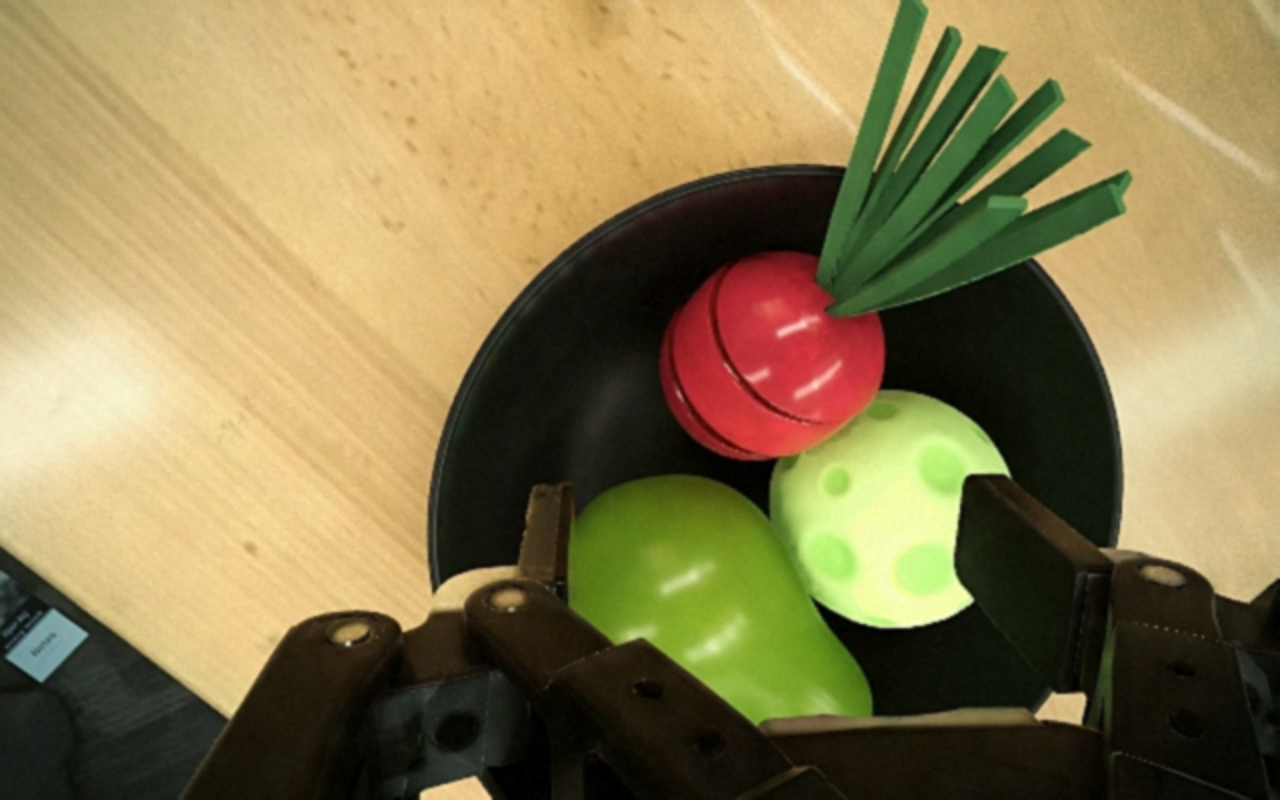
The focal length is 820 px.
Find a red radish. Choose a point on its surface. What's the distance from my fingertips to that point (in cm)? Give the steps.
Where the fingertips would meet: pixel (755, 512), depth ≈ 16.2 cm
Red radish: pixel (879, 261), depth ≈ 18.0 cm
Forward = object depth − fingertip depth = 18.0 − 16.2 = 1.8 cm
Right of the fingertips ≈ 2.9 cm
Down from the fingertips ≈ -5.3 cm
Distance = √(forward² + right² + down²) = √(1.8² + 2.9² + (-5.3)²) = 6.3 cm
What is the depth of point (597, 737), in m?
0.079
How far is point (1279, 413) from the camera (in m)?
0.279
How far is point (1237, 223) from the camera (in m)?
0.262
